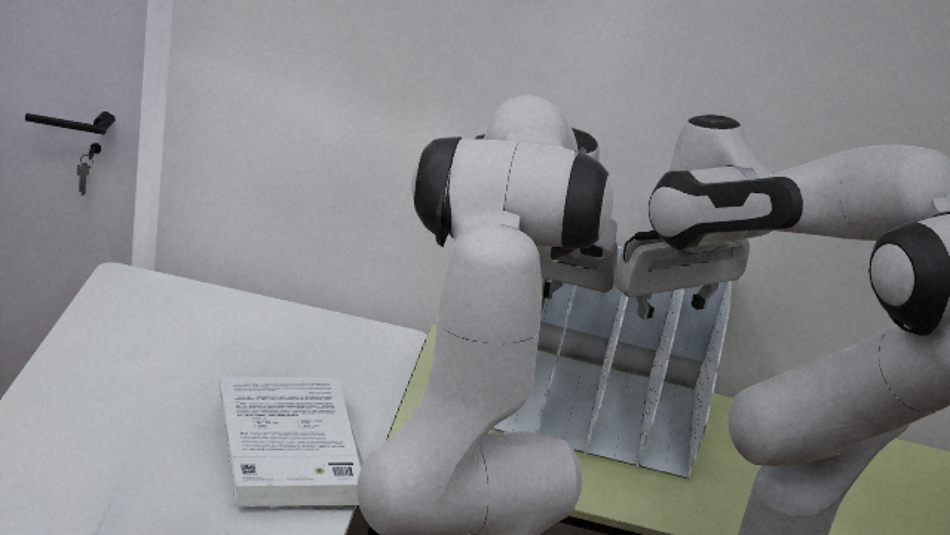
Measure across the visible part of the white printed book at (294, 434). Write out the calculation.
Actual size ≈ 18.7 cm
Endpoints: (225, 436), (351, 434)
Apparent size = √((351 - 225)² + (436 - 434)²) = 126 px
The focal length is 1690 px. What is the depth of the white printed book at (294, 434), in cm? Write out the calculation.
Depth = focal length · actual size / apparent size = 1690 · 18.7 / 126 = 250.8 cm
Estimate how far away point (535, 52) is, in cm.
261.4
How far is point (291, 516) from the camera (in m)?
2.424
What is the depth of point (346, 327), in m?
2.863
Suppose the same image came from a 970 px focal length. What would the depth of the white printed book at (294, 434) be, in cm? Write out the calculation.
Depth = focal length · actual size / apparent size = 970 · 18.7 / 126 = 144.0 cm
